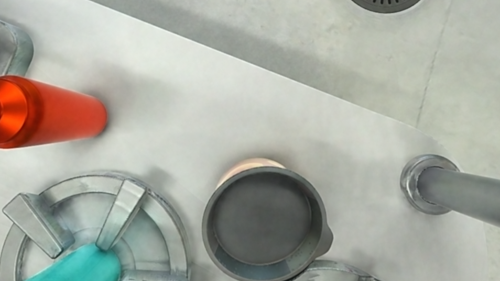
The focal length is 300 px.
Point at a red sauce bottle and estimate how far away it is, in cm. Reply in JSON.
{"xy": [6, 99], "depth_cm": 13.4}
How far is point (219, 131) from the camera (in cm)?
22.1
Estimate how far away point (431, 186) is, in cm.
19.5
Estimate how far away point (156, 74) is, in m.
0.224
